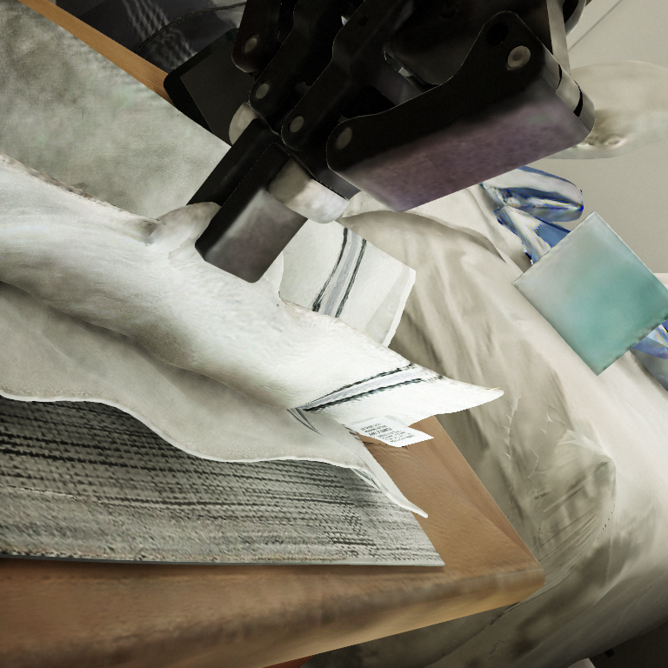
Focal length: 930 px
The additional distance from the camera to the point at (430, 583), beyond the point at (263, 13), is 0.125 m.
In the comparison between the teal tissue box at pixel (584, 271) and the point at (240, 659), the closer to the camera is the point at (240, 659).
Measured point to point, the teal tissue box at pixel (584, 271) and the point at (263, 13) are 0.720 m apart.
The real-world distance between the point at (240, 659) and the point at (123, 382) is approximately 0.091 m.
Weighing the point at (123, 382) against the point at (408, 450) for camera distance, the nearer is the point at (123, 382).
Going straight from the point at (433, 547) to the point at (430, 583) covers 0.025 m.
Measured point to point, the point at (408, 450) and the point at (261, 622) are 0.210 m apart.
